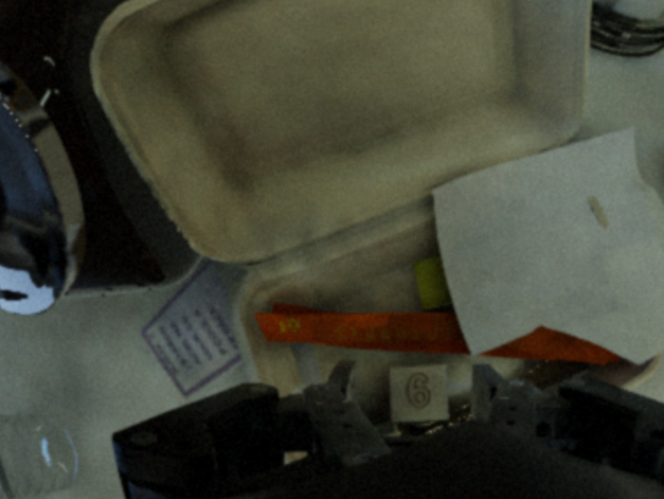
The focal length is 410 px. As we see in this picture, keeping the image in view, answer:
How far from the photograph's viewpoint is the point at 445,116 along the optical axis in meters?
0.24

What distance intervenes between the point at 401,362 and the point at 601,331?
11.7 cm

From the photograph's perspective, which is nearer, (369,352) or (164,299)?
(369,352)

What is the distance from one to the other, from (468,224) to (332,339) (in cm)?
10.1

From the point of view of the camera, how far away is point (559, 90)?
7.73 inches

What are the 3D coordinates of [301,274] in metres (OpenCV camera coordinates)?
(-0.018, 0.015, 0.236)

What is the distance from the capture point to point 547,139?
8.54 inches

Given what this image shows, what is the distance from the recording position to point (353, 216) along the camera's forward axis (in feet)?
0.75

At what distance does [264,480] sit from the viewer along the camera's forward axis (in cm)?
7.4

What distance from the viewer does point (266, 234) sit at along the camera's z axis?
0.23 m

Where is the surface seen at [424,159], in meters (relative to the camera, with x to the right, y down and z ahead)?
(0.054, -0.053, 0.229)

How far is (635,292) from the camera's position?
7.28 inches

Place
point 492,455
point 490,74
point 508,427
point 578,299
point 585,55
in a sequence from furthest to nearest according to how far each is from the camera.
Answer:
1. point 490,74
2. point 578,299
3. point 585,55
4. point 508,427
5. point 492,455

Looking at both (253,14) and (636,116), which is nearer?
(253,14)

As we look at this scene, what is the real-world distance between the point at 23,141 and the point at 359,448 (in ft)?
0.48

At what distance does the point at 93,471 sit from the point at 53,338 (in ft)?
0.36

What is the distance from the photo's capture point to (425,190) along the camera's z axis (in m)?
0.22
